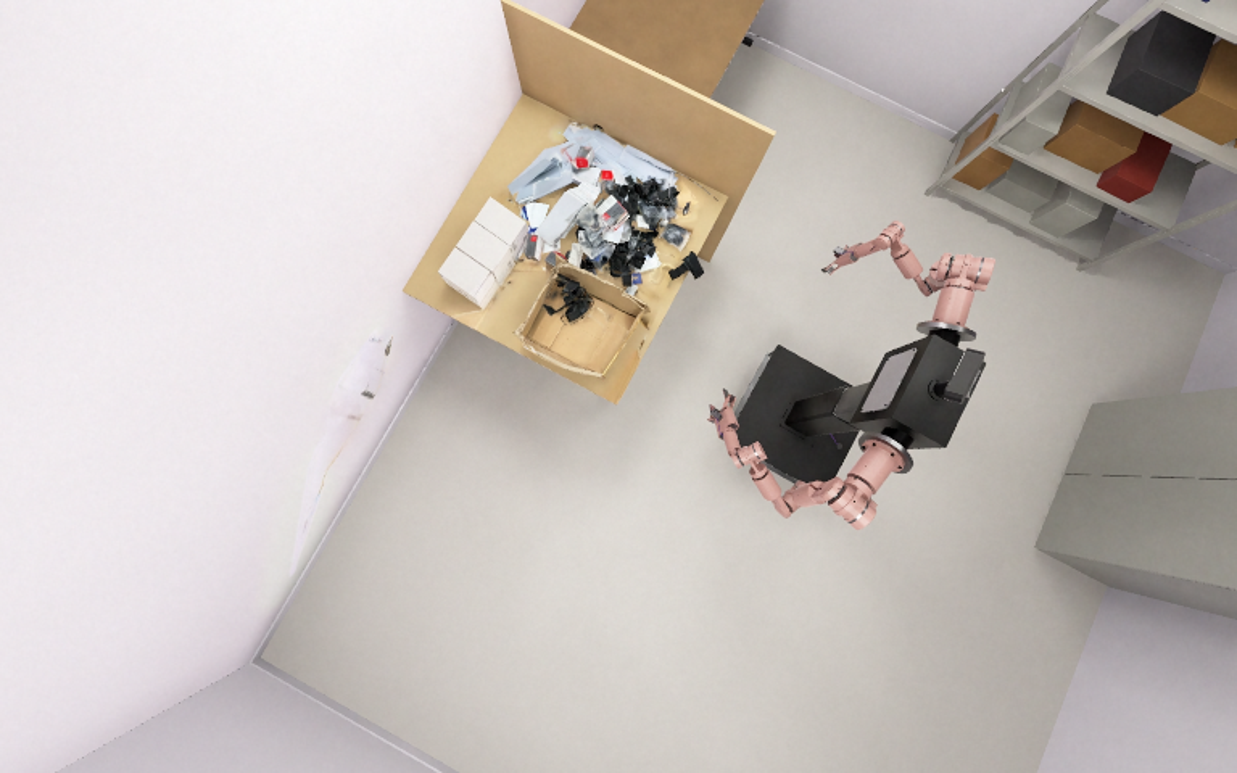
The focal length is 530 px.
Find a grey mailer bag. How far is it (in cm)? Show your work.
Pixel: (535, 182)
Edge pixels: (514, 198), (558, 166)
Apparent size = √((558 - 514)² + (198 - 166)²) = 54 px
Actual size ≈ 24.3 cm
Distance = focal length × actual size / apparent size = 530 × 24.3 / 54 = 238.5 cm
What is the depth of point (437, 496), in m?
2.91
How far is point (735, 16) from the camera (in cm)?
253.4
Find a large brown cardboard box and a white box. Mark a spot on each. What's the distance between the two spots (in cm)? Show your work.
Large brown cardboard box: at (595, 329), depth ≈ 229.1 cm
White box: at (487, 258), depth ≈ 216.6 cm
Difference across the image ≈ 51.7 cm
Depth difference = 229.1 - 216.6 = 12.5 cm
Distance = √(difference across the image² + depth difference²) = √(51.7² + 12.5²) = 53.2 cm
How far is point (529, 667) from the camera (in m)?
2.80
